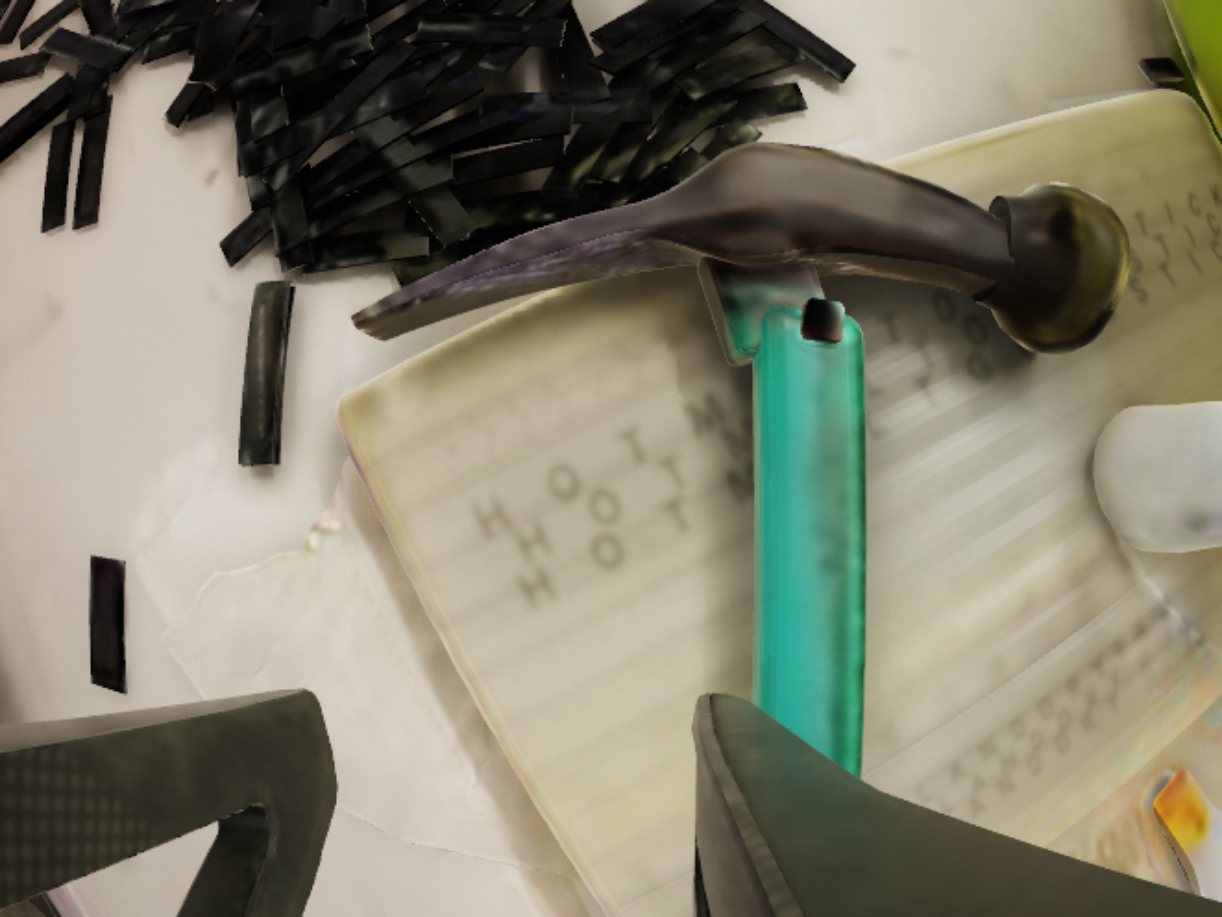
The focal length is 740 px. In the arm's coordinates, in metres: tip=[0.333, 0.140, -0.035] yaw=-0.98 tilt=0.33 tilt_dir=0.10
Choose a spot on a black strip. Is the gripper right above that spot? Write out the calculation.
Black strip: pixel (91, 183)
Where the gripper would land: (527, 647)
Gap right in the picture ≈ -0.124 m
Gap up in the picture ≈ 0.112 m
Picture right, in the arm's axes = (cos(yaw), sin(yaw)) = (cos(-0.98), sin(-0.98)) = (0.557, -0.830)
Picture up, in the arm's axes = (-sin(yaw), cos(yaw)) = (0.830, 0.557)
Move = gap right × picture right + gap up × picture up = -0.124 × (0.557, -0.830) + 0.112 × (0.830, 0.557) = (0.024, 0.165) m
Goal = tip + move = (0.333, 0.140) + (0.024, 0.165) = (0.357, 0.305) m
Distance to move = √(0.024² + 0.165²) = 0.167 m
Lined up (within 0.02 m)? 0.167 ≥ 0.02, so no
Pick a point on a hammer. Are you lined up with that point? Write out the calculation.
Hammer: pixel (1080, 252)
Where the gripper would land: (527, 647)
Gap right in the picture ≈ 0.100 m
Gap up in the picture ≈ 0.075 m
Picture right, in the arm's axes = (cos(yaw), sin(yaw)) = (cos(-0.98), sin(-0.98)) = (0.557, -0.830)
Picture up, in the arm's axes = (-sin(yaw), cos(yaw)) = (0.830, 0.557)
Move = gap right × picture right + gap up × picture up = 0.100 × (0.557, -0.830) + 0.075 × (0.830, 0.557) = (0.118, -0.041) m
Goal = tip + move = (0.333, 0.140) + (0.118, -0.041) = (0.451, 0.099) m
Distance to move = √(0.118² + (-0.041)²) = 0.125 m
Lined up (within 0.02 m)? 0.125 ≥ 0.02, so no
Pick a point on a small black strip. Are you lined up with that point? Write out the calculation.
Small black strip: pixel (104, 605)
Where the gripper would land: (527, 647)
Gap right in the picture ≈ -0.107 m
Gap up in the picture ≈ 0.004 m
Picture right, in the arm's axes = (cos(yaw), sin(yaw)) = (cos(-0.98), sin(-0.98)) = (0.557, -0.830)
Picture up, in the arm's axes = (-sin(yaw), cos(yaw)) = (0.830, 0.557)
Move = gap right × picture right + gap up × picture up = -0.107 × (0.557, -0.830) + 0.004 × (0.830, 0.557) = (-0.056, 0.091) m
Goal = tip + move = (0.333, 0.140) + (-0.056, 0.091) = (0.277, 0.231) m
Distance to move = √((-0.056)² + 0.091²) = 0.107 m
Lined up (within 0.02 m)? 0.107 ≥ 0.02, so no
